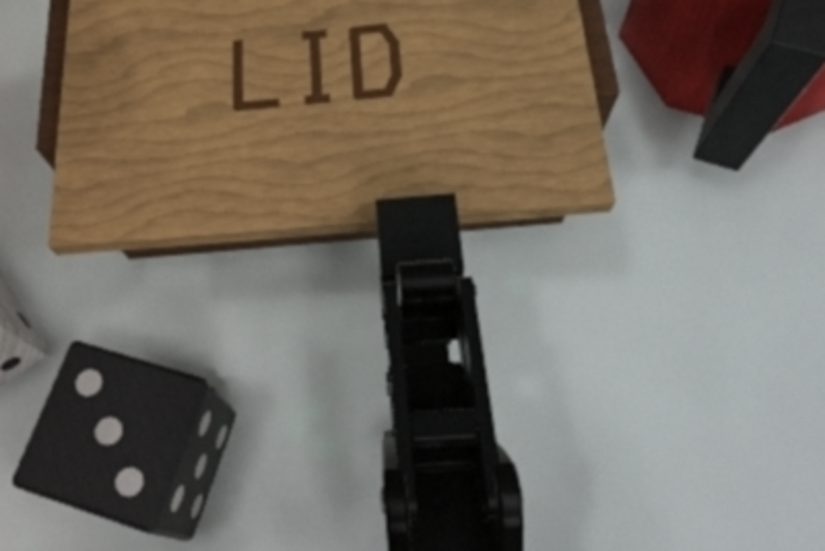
- How far should the jaws open to grab the black die seen at (155, 477)? No need to be exact. Reply in plain English.
- The true width of the black die seen at (155, 477) is 6 centimetres.
- what depth is the lid seen at (310, 131) at
No need to be exact. Reply in plain English.
- The camera sees the lid seen at (310, 131) at a depth of 22 centimetres.
- i need the depth for the black die seen at (155, 477)
No need to be exact. Reply in plain English.
- The black die seen at (155, 477) has a depth from the camera of 23 centimetres.
